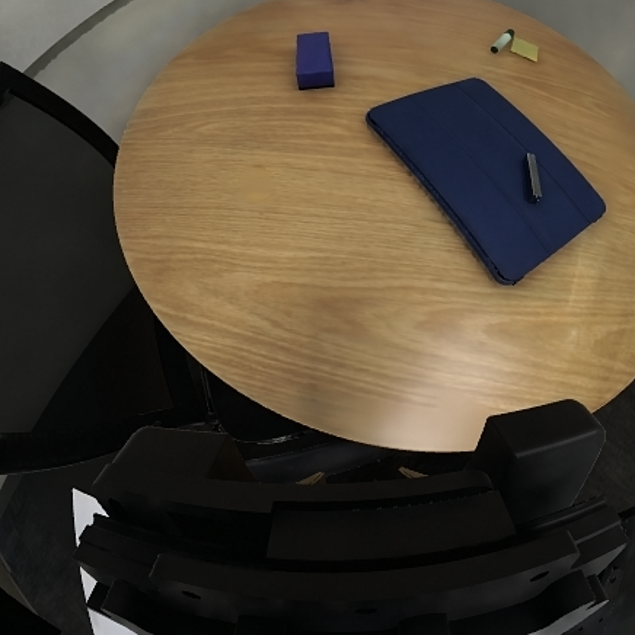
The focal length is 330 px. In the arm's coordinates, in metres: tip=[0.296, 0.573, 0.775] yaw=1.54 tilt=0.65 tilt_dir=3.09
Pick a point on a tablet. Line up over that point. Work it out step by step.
Tablet: at (488, 150)
Going straight down, the gripper lands at: (354, 414)
Error right in the image: about 0.170 m
Error up in the image: about 0.282 m
Image right, in the arm's axes = (cos(yaw), sin(yaw)) = (cos(1.54), sin(1.54)) = (0.031, 1.000)
Image up, in the arm's axes = (-sin(yaw), cos(yaw)) = (-1.000, 0.031)
Move = error right * image right + error up * image up = 0.170 * (0.031, 1.000) + 0.282 * (-1.000, 0.031) = (-0.277, 0.179) m
New position = tip + move = (0.296, 0.573) + (-0.277, 0.179) = (0.019, 0.752) m
Distance to move = sqrt((-0.277)^2 + 0.179^2) = 0.330 m
Lined up before the move (within 0.02 m)? 0.330 >= 0.02, so no
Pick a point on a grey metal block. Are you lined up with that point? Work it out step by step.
Grey metal block: at (530, 168)
Going straight down, the gripper lands at: (354, 414)
Error right in the image: about 0.205 m
Error up in the image: about 0.244 m
Image right, in the arm's axes = (cos(yaw), sin(yaw)) = (cos(1.54), sin(1.54)) = (0.031, 1.000)
Image up, in the arm's axes = (-sin(yaw), cos(yaw)) = (-1.000, 0.031)
Move = error right * image right + error up * image up = 0.205 * (0.031, 1.000) + 0.244 * (-1.000, 0.031) = (-0.238, 0.213) m
New position = tip + move = (0.296, 0.573) + (-0.238, 0.213) = (0.058, 0.786) m
Distance to move = sqrt((-0.238)^2 + 0.213^2) = 0.319 m
Lined up (within 0.02 m)? 0.319 >= 0.02, so no
